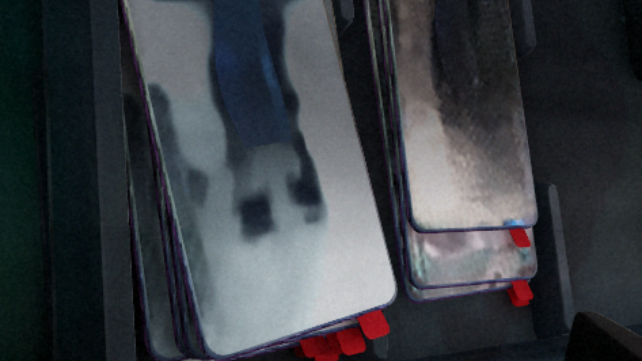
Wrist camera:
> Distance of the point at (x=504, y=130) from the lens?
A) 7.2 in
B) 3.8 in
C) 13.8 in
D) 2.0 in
C
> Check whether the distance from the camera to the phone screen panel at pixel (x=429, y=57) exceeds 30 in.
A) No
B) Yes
A
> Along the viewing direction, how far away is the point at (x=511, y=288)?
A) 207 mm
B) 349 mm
B
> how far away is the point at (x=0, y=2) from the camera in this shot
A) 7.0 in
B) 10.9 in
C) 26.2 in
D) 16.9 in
B
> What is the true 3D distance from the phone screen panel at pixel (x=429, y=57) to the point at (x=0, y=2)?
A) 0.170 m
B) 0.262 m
A
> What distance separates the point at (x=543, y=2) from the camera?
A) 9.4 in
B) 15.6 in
B
